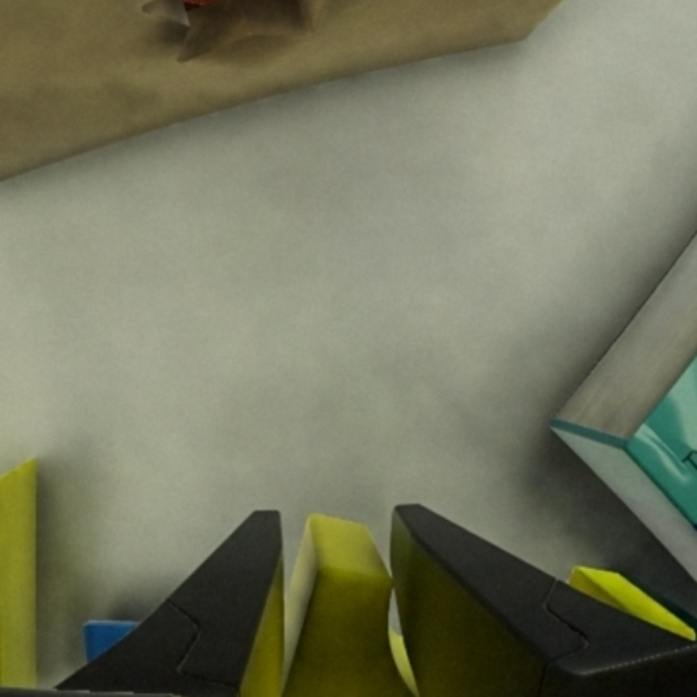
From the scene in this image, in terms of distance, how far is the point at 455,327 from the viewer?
168 millimetres

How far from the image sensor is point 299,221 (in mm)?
163

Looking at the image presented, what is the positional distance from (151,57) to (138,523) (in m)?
0.103

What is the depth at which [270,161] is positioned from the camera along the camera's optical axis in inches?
6.35

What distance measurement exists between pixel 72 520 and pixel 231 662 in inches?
4.49

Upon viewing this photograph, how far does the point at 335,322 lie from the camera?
0.164m

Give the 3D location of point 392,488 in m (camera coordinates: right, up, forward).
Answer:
(0.010, -0.032, 0.167)

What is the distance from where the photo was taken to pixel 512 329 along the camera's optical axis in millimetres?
169

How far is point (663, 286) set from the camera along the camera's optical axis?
169 mm

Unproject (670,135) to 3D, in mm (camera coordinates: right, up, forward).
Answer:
(86, 56, 174)

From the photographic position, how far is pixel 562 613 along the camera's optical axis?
67 mm

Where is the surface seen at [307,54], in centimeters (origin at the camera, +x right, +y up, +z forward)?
(-0.7, 6.0, 14.0)

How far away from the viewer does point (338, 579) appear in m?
0.091

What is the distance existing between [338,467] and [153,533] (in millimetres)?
46

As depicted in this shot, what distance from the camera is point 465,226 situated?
167 mm
